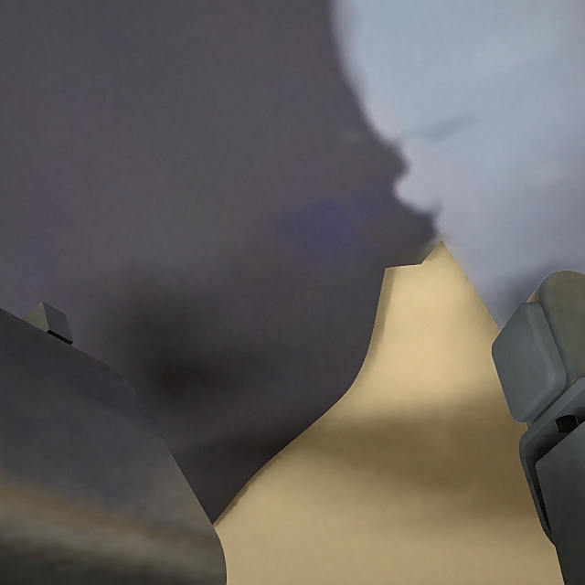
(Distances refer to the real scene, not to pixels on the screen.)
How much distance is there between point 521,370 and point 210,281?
92mm

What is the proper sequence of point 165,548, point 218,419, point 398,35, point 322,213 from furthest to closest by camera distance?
point 218,419 → point 322,213 → point 398,35 → point 165,548

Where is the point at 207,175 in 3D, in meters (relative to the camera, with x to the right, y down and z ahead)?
(-0.022, -0.031, 0.178)

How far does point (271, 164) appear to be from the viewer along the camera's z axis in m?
0.177

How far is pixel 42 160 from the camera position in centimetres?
18.5

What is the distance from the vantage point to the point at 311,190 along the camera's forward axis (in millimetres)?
179

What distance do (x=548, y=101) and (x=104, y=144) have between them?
0.362ft

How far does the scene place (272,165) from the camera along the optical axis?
0.582 ft

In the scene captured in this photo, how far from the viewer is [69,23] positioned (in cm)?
16.3

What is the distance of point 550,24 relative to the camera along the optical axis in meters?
0.155

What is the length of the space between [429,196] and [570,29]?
49 millimetres

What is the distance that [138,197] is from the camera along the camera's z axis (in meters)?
0.182

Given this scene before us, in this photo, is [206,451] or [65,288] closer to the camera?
[65,288]

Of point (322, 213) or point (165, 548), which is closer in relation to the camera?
point (165, 548)

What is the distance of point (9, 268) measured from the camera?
0.197 m

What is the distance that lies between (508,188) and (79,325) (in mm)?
128

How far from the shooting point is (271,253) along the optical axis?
188 mm

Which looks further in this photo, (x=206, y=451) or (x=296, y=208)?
(x=206, y=451)

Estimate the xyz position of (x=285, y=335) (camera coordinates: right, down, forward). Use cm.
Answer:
(-0.2, 1.3, 19.8)

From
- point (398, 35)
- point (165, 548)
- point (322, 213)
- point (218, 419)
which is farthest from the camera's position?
point (218, 419)

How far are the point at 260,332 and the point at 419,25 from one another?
0.300ft

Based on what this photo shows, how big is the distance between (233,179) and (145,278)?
41 millimetres

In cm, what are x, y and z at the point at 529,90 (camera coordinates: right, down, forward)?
(5.6, -4.7, 16.1)
